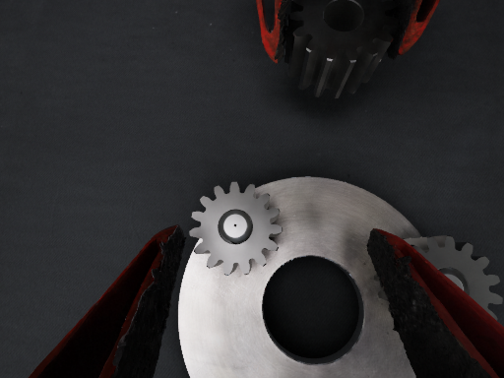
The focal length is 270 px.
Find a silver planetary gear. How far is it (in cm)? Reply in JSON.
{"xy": [255, 244], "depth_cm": 11.8}
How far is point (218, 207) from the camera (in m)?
0.122
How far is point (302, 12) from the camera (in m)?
0.105
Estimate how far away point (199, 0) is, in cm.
19.1
